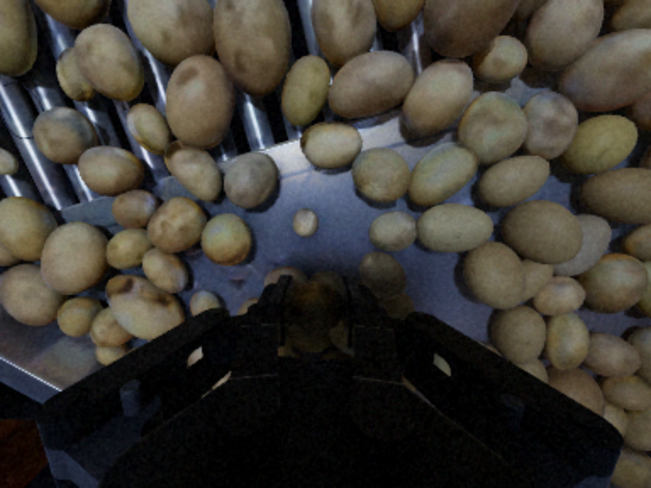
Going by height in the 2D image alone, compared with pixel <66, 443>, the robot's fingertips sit higher.
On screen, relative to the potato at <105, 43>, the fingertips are lower.
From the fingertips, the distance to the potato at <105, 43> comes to 20.0 centimeters.
